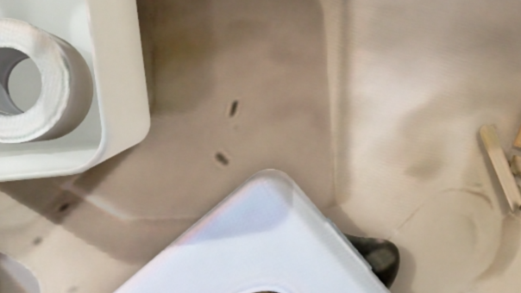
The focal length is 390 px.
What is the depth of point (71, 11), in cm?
19.7
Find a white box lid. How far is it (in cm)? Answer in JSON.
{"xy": [300, 246], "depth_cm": 19.4}
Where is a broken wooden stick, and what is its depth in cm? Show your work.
Position in the image: (490, 135)
Edges: (483, 124), (518, 208)
Size in the image = √((518 − 483)² + (208 − 124)²) = 91 px
True size ≈ 5.2 cm
Distance from the camera = focal length × true size ÷ size in the image = 390 × 5.2 ÷ 91 = 22.3 cm
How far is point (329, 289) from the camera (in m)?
0.196
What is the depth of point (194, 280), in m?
0.196
